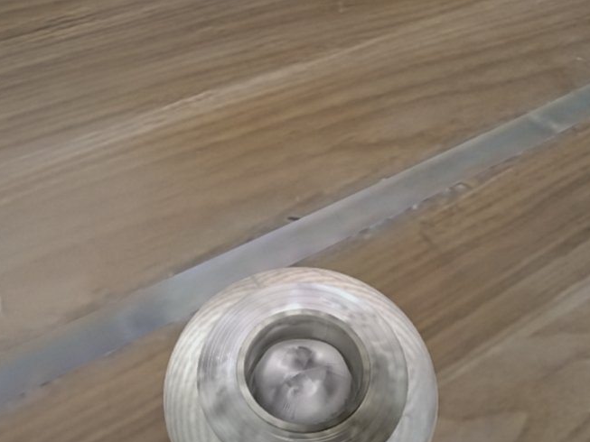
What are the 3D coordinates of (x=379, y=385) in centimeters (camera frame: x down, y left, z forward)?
(2.8, -1.4, 10.5)

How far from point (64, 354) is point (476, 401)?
0.144 metres

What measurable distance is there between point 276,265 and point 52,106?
0.454ft

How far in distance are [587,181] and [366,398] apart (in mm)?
218

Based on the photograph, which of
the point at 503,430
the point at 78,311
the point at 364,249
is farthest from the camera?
the point at 364,249

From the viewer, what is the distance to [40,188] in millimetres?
266

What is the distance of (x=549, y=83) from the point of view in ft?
1.055

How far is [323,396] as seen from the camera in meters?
0.106

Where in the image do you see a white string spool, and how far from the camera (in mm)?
(277,397), 106 mm

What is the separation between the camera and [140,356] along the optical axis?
21.9 cm

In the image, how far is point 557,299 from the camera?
9.40 inches

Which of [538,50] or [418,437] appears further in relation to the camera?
[538,50]

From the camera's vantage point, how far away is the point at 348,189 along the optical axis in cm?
27.1

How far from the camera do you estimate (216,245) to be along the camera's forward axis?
25.0cm

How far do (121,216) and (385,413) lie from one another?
181 mm

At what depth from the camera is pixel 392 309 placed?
0.116 metres

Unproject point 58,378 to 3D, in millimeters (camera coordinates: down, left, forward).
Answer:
(53, 80, 213)

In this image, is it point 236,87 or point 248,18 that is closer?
point 236,87
